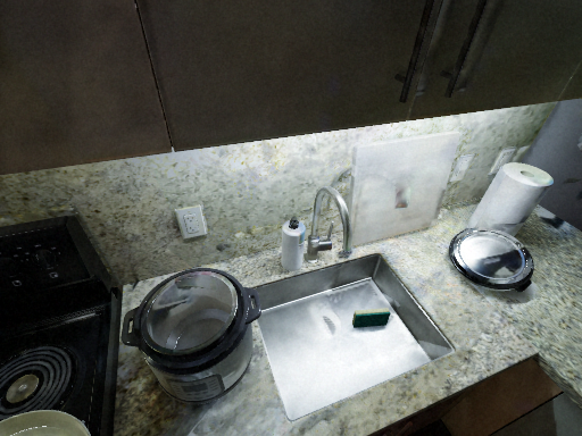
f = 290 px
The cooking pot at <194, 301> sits 79 cm from the camera.
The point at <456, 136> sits 102 cm from the camera.
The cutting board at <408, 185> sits 105 cm from the camera.
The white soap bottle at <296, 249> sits 94 cm from the camera.
